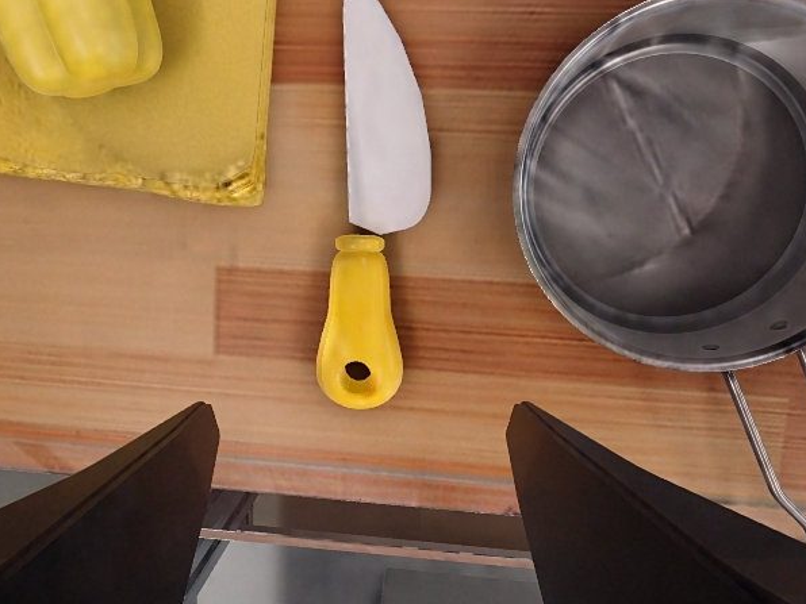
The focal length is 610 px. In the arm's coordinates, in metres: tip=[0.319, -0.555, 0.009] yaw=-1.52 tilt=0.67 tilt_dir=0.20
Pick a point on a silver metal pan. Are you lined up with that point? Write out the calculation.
Silver metal pan: at (717, 196)
Going straight down, the gripper lands at: (389, 337)
Error right in the picture ≈ 0.098 m
Error up in the picture ≈ 0.044 m
Picture right, in the arm's axes = (cos(yaw), sin(yaw)) = (cos(-1.52), sin(-1.52)) = (0.051, -0.999)
Picture up, in the arm's axes = (-sin(yaw), cos(yaw)) = (0.999, 0.051)
Move = error right × picture right + error up × picture up = 0.098 × (0.051, -0.999) + 0.044 × (0.999, 0.051) = (0.049, -0.096) m
New position = tip + move = (0.319, -0.555) + (0.049, -0.096) = (0.368, -0.651) m
Length of the move = √(0.049² + (-0.096)²) = 0.108 m
Lined up (within 0.02 m)? 0.108 ≥ 0.02, so no
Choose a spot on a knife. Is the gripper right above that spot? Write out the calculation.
Knife: at (394, 174)
Going straight down, the gripper lands at: (389, 337)
Error right in the picture ≈ 0.001 m
Error up in the picture ≈ 0.050 m
Picture right, in the arm's axes = (cos(yaw), sin(yaw)) = (cos(-1.52), sin(-1.52)) = (0.051, -0.999)
Picture up, in the arm's axes = (-sin(yaw), cos(yaw)) = (0.999, 0.051)
Move = error right × picture right + error up × picture up = 0.001 × (0.051, -0.999) + 0.050 × (0.999, 0.051) = (0.050, 0.002) m
New position = tip + move = (0.319, -0.555) + (0.050, 0.002) = (0.369, -0.553) m
Length of the move = √(0.050² + 0.002²) = 0.050 m
Lined up (within 0.02 m)? 0.050 ≥ 0.02, so no
